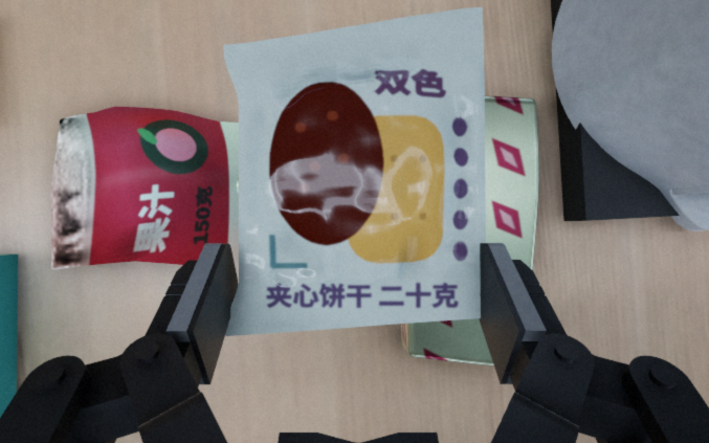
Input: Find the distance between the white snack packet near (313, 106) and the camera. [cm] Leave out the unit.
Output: 12.6
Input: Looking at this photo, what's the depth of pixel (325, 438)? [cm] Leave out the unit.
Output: 8.1
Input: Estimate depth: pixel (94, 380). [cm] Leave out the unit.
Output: 9.4
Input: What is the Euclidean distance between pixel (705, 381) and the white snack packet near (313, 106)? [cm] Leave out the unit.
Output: 27.4
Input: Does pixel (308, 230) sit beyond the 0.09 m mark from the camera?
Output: Yes.
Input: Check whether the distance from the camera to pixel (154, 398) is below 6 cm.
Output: No.
